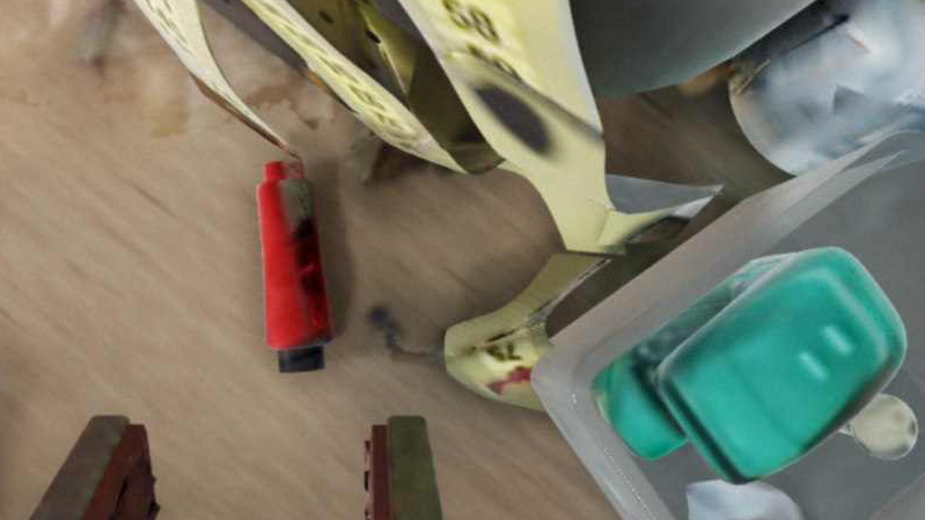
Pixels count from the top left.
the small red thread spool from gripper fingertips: 2.9 inches
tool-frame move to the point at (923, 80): right: 4.8 inches, up: 1.8 inches, forward: 2.1 inches
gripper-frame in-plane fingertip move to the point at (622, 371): right: 3.0 inches, down: 1.0 inches
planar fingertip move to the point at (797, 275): right: 4.0 inches, up: 0.3 inches
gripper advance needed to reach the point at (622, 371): 2.4 inches
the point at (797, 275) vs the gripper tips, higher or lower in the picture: higher
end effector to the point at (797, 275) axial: 1.8 inches
